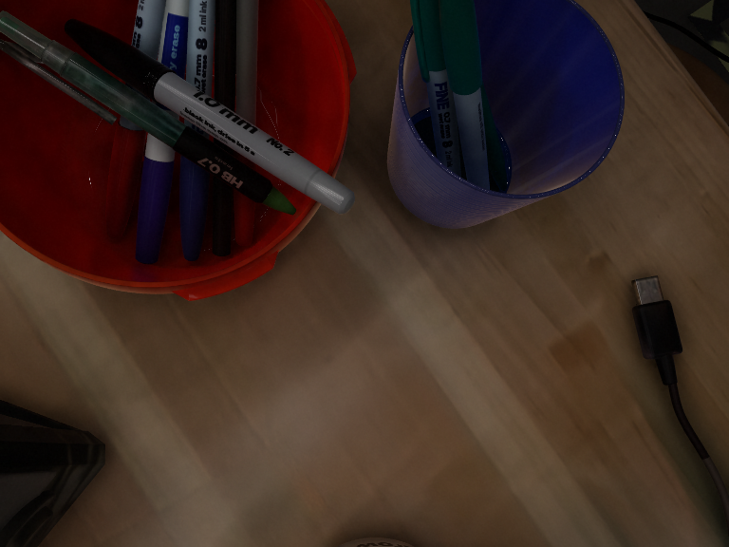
Hey, which is nearer the camera, the black capped marker @ column 251, row 138 or the surface at column 509, row 252?
Of the black capped marker @ column 251, row 138 and the surface at column 509, row 252, the one in front from the camera's view is the black capped marker @ column 251, row 138.

Depth-wise, which is further back, the surface at column 725, row 58 or the translucent green pencil @ column 172, row 130?
Of the surface at column 725, row 58 and the translucent green pencil @ column 172, row 130, the one sitting further away is the surface at column 725, row 58.

In this image, is the black pen @ column 228, row 19 over 10 centimeters away from the camera? (yes/no)
yes

How far is the translucent green pencil @ column 172, row 130 located from the surface at column 615, row 392 (cm)?
The estimated distance from the surface at column 615, row 392 to the translucent green pencil @ column 172, row 130 is 23.0 centimeters.

In this image, which is closer: the surface at column 15, row 55 or the surface at column 533, row 452?
Measured from the camera, the closer of the surface at column 15, row 55 and the surface at column 533, row 452 is the surface at column 15, row 55.

How far from the camera would you say the surface at column 615, row 392 is (cm)?
From the lens, the surface at column 615, row 392 is about 33.1 centimeters away.

Estimate the camera's range to the surface at column 636, row 148. Measure in cm.
The surface at column 636, row 148 sits 35.2 centimeters from the camera.

How far is the surface at column 647, row 512 from me, looking through this camera (cm)?
The surface at column 647, row 512 sits 32.4 centimeters from the camera.

